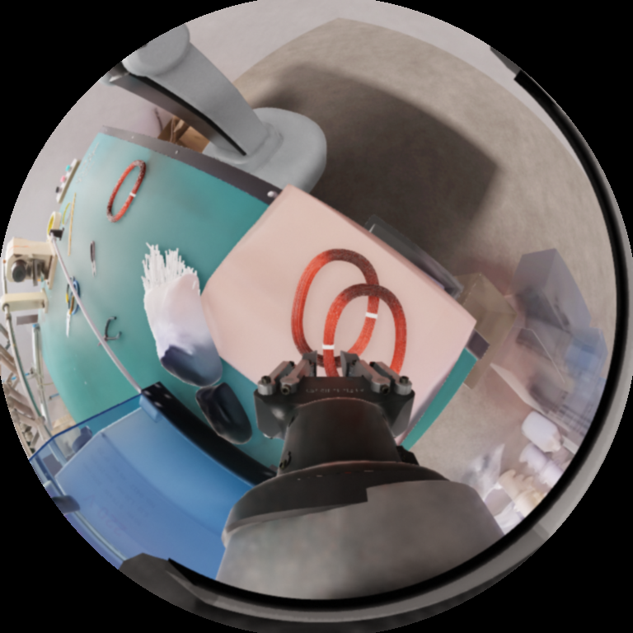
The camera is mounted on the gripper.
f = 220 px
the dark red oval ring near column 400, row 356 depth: 26.1 cm
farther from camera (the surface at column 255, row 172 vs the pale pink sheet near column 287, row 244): the surface at column 255, row 172
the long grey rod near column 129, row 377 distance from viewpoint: 27.4 cm
